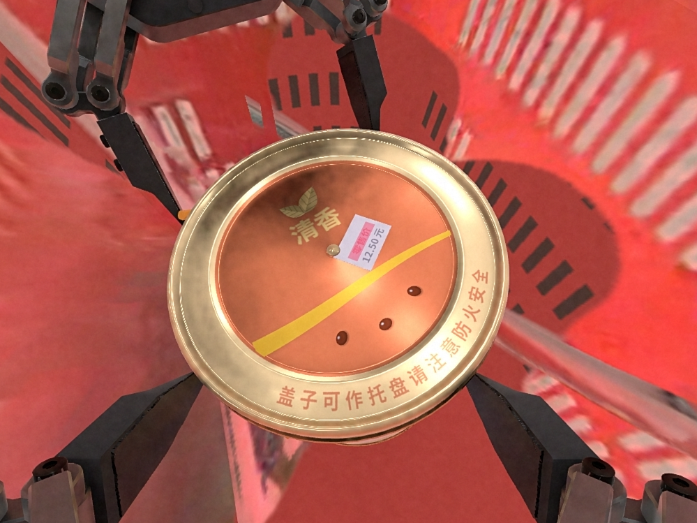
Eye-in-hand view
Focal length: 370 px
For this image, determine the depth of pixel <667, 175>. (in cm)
around 16.4 centimetres
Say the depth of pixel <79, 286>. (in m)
around 0.190 metres
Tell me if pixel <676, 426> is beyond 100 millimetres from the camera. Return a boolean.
true
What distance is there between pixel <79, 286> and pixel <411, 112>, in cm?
around 29.6 centimetres
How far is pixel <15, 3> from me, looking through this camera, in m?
around 0.196 metres
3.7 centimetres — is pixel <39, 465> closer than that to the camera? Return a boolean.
false
